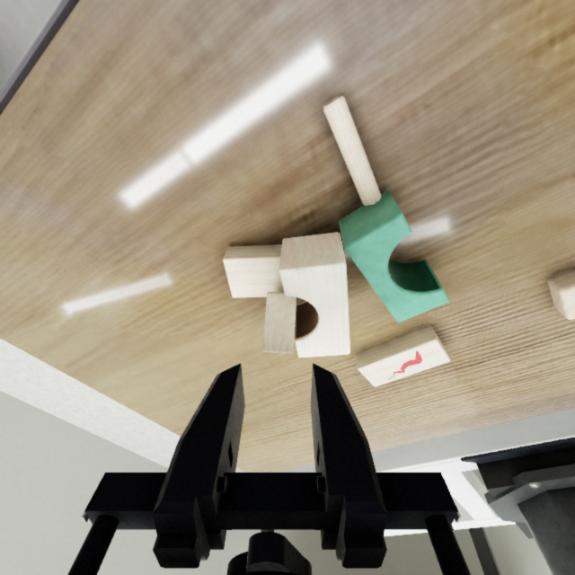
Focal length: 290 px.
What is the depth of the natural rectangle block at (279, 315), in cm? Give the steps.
Real size ≈ 2.7 cm
Endpoints: (278, 353), (281, 292)
Size in pixels = √((281 − 278)² + (353 − 292)²) = 61 px
Depth = focal length × real size ÷ size in pixels = 290 × 2.7 ÷ 61 = 12.8 cm
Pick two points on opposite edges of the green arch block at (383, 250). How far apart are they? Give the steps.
Real size ≈ 6.3 cm
Endpoints: (360, 207), (418, 314)
Size in pixels = √((418 − 360)² + (314 − 207)²) = 122 px
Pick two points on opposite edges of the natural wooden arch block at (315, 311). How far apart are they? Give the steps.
Real size ≈ 6.4 cm
Endpoints: (310, 235), (319, 356)
Size in pixels = √((319 − 310)² + (356 − 235)²) = 121 px
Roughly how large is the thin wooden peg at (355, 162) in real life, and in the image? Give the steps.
Real size ≈ 4.7 cm
Endpoints: (332, 99), (371, 204)
Size in pixels = √((371 − 332)² + (204 − 99)²) = 112 px
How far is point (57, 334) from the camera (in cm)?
22.5
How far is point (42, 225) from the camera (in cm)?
16.5
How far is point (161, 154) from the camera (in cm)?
13.8
